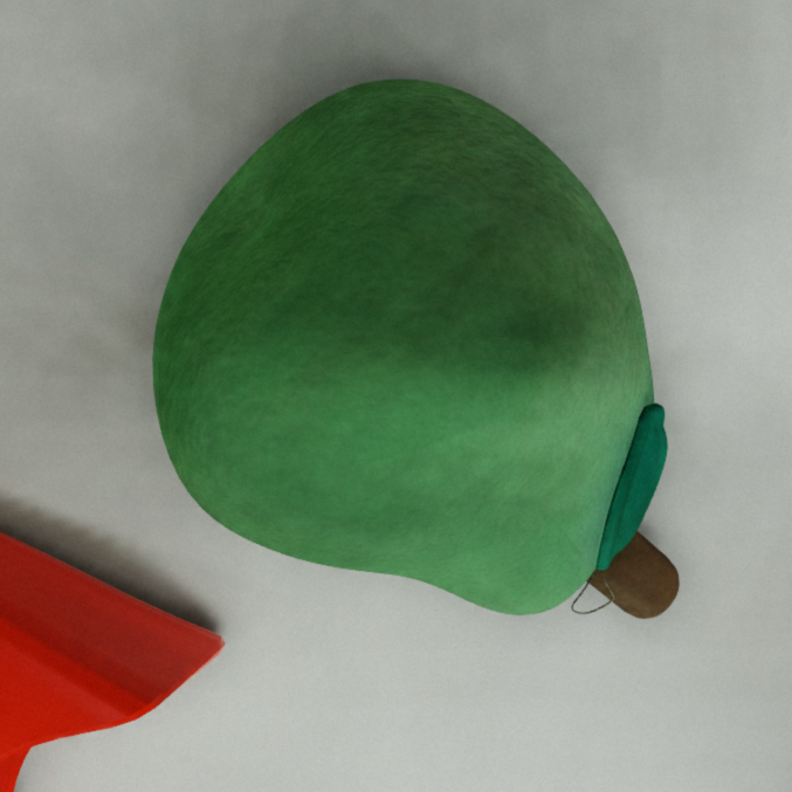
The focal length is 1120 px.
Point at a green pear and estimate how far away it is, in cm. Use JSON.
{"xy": [495, 370], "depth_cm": 12.5}
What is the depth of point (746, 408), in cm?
18.7
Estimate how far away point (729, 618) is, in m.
0.20
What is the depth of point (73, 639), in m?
0.17
